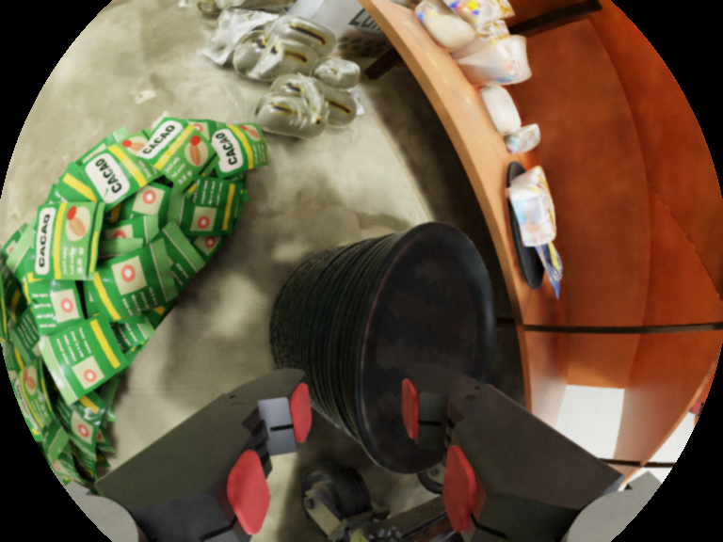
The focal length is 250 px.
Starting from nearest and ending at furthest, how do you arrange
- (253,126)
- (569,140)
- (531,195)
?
(253,126) < (531,195) < (569,140)

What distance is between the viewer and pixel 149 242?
0.180 m

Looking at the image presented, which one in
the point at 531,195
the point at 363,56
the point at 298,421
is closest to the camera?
the point at 298,421

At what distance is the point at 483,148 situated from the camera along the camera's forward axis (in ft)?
1.134

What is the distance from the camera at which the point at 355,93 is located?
423 mm

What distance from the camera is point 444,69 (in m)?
0.308

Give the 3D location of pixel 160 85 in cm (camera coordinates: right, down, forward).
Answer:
(-30.8, -28.5, 22.5)

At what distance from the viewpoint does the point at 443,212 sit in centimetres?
61.7

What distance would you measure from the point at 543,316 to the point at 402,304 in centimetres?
55.7

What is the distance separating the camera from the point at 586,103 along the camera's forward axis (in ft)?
1.632

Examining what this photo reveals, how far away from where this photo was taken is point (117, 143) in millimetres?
139

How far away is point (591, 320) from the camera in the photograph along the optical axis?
0.901 metres

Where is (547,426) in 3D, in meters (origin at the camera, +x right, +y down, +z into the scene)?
(0.068, 0.057, 0.063)

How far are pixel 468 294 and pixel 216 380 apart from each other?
35.0 centimetres

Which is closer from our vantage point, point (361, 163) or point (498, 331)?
point (361, 163)

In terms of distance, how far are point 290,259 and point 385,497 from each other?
0.603 metres

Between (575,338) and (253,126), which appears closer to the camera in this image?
(253,126)

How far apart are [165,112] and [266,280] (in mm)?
305

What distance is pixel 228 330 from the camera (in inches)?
11.80

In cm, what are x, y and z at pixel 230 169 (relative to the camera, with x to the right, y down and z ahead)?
(-14.4, -11.1, 23.7)

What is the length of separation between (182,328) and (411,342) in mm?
276

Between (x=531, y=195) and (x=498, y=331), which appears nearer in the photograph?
(x=531, y=195)

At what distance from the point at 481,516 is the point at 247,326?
1.093ft
